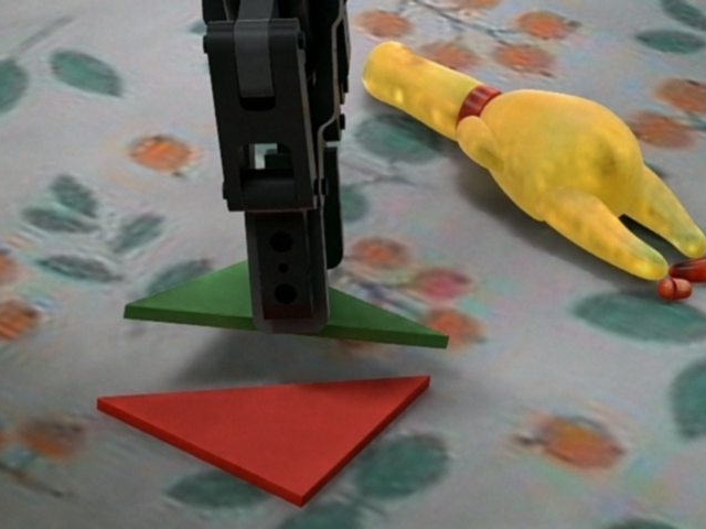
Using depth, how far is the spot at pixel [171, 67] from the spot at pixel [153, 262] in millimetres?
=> roughly 118 mm
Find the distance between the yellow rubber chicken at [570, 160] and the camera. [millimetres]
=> roughly 899 mm
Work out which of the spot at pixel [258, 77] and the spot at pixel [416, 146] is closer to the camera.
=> the spot at pixel [258, 77]
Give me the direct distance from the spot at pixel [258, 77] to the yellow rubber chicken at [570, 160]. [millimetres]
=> roughly 181 mm
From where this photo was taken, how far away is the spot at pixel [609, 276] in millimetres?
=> roughly 894 mm
